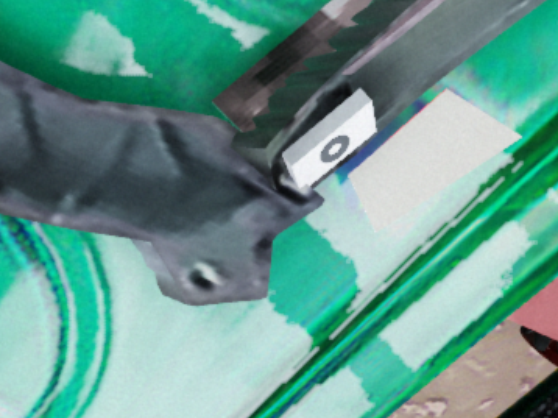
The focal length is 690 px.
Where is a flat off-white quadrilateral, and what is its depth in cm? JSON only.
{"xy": [457, 138], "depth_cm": 15.9}
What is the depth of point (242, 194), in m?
0.150
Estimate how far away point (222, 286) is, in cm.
15.3
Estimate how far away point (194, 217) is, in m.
0.151
